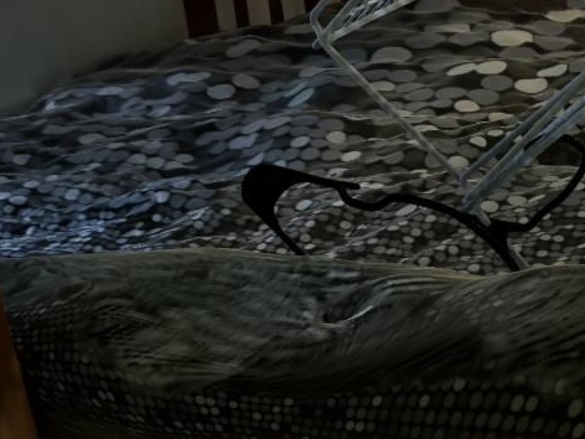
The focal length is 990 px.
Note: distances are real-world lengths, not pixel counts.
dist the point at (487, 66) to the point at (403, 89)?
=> Approximately 0.5 feet
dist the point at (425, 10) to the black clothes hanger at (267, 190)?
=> Approximately 4.8 feet
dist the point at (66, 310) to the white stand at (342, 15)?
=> Approximately 1.4 feet
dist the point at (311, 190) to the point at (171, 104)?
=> Approximately 2.1 feet
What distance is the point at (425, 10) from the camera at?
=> Approximately 7.4 feet
